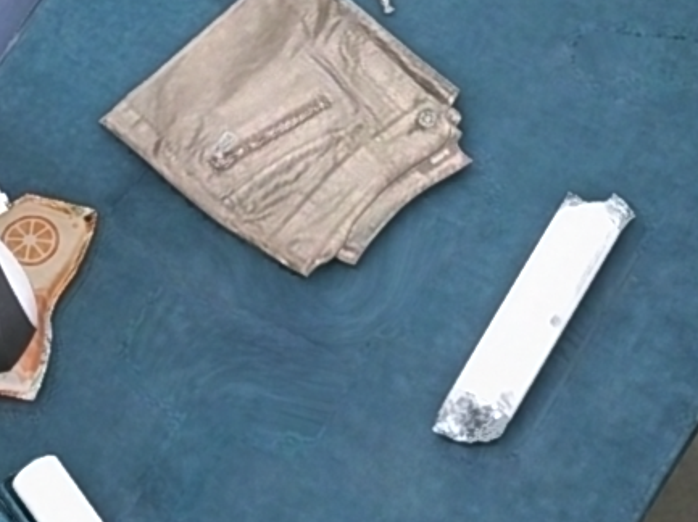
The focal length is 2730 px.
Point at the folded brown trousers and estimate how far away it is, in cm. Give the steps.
Position in the image: (303, 74)
Edges: (197, 35), (399, 209)
Span in the image = √((399 − 197)² + (209 − 35)²) = 267 px
True span ≈ 24.3 cm
Distance = focal length × true span / span in the image = 2730 × 24.3 / 267 = 248.5 cm
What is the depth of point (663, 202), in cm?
238.8
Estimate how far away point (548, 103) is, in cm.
242.0
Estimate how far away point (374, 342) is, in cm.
233.6
